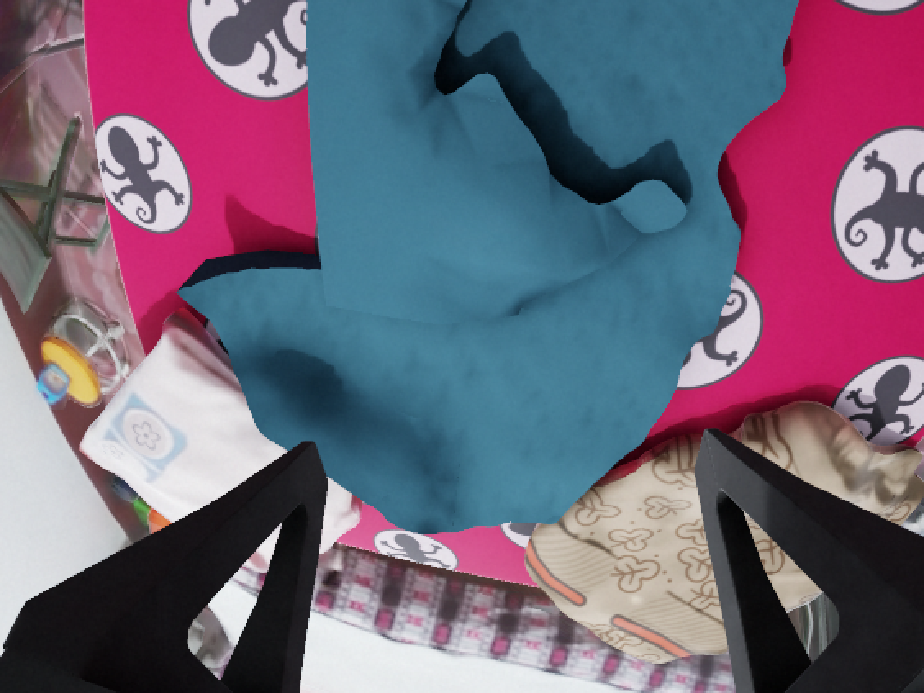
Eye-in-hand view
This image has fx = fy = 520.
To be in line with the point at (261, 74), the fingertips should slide 165 mm left.
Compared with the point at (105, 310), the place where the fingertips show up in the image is lower.
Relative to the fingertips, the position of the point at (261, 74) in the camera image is higher.
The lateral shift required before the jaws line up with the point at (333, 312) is 134 mm left.
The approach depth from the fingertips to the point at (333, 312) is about 266 mm.
